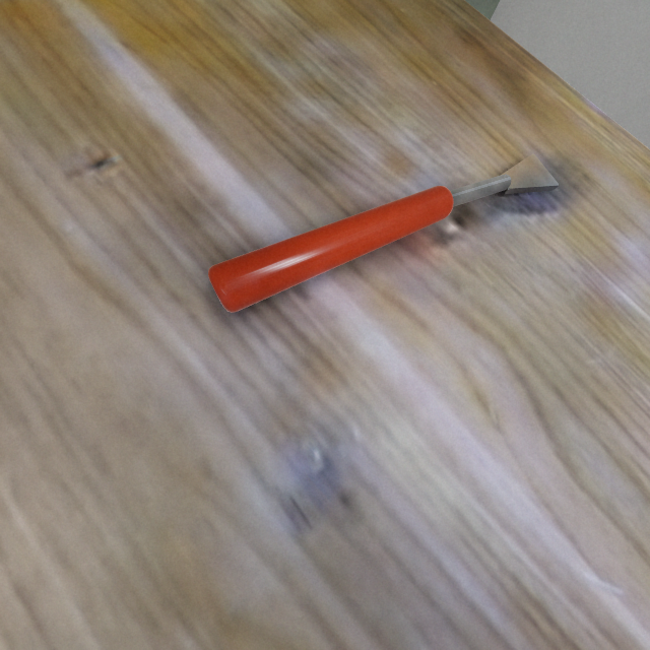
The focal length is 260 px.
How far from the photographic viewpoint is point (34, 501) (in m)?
0.071

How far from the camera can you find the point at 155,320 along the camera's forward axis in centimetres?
8.9

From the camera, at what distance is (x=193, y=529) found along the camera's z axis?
74 millimetres

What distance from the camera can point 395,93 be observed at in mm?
139

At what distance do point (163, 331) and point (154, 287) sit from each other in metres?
0.017

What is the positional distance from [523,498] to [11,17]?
11.70 inches

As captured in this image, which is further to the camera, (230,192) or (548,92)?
(548,92)

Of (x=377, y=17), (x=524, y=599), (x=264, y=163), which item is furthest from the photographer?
(x=377, y=17)

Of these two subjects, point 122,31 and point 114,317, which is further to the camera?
point 122,31

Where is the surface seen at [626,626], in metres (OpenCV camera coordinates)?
(0.096, 0.096, 0.082)

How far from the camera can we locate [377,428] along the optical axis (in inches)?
3.50

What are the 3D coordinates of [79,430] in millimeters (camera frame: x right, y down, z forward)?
(-74, 32, 77)

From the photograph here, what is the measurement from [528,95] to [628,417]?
183mm

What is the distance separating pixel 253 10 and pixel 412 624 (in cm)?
28.0

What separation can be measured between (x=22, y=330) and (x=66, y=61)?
0.418 feet

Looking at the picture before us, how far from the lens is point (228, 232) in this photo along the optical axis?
0.103m

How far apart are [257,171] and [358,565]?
0.150 meters

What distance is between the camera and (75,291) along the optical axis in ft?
0.291

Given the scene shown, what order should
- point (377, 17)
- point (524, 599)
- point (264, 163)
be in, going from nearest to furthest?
1. point (524, 599)
2. point (264, 163)
3. point (377, 17)

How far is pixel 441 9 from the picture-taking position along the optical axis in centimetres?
16.8

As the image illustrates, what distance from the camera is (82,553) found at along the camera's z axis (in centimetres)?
7.0

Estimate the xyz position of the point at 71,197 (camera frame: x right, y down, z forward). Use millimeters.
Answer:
(-97, -49, 98)

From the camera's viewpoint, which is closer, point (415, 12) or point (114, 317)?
point (114, 317)
